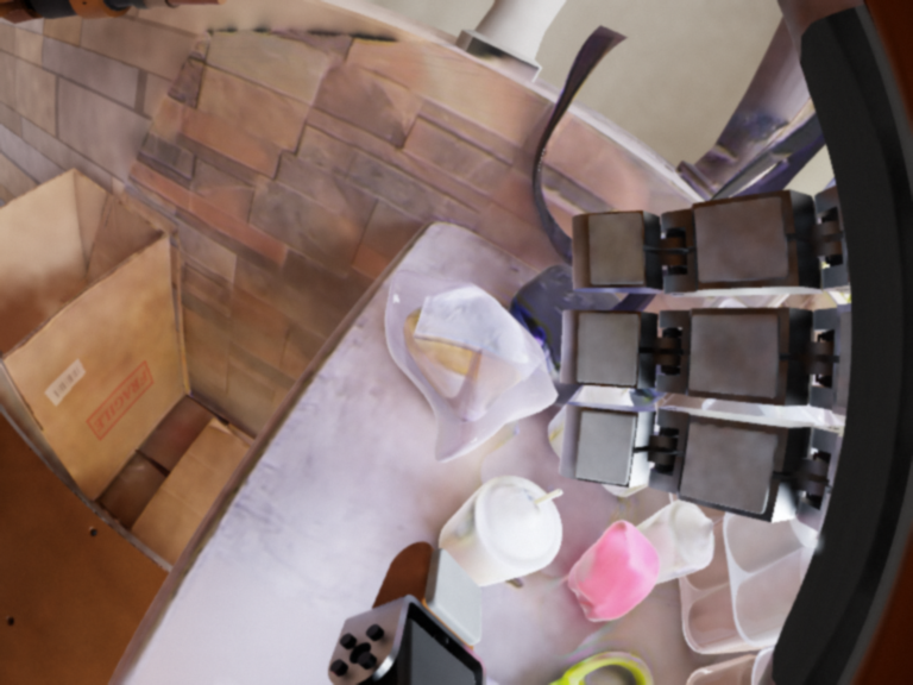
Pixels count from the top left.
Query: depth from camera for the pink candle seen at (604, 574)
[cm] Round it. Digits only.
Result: 16
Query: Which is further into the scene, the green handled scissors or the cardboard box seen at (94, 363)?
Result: cardboard box
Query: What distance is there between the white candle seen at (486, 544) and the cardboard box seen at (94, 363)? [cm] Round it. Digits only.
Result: 50
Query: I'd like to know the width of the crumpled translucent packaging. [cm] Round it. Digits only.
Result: 7
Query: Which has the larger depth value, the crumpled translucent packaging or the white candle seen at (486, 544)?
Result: crumpled translucent packaging
